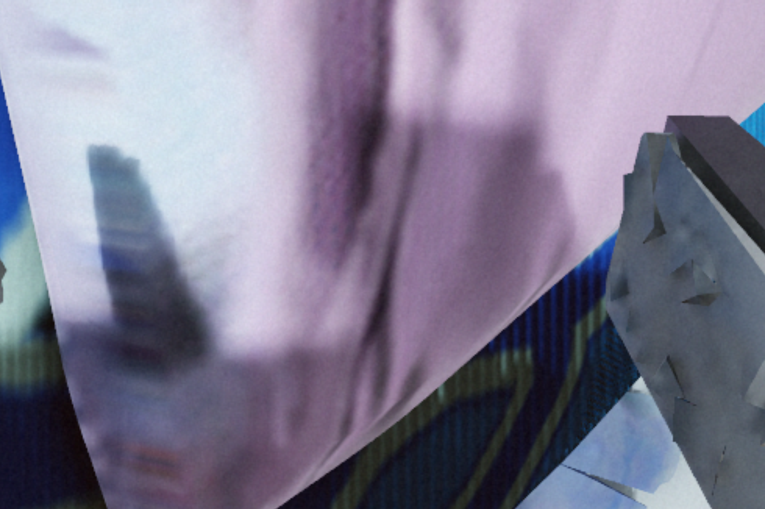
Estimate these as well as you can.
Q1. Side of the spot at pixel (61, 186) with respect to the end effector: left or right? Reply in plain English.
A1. Pretty sure it's left.

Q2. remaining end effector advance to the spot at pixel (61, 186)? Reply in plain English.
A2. 3.7 cm more.

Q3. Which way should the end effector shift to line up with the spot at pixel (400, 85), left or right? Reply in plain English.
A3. That's right.

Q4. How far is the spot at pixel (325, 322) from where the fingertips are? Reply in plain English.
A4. Approximately 6.0 cm.

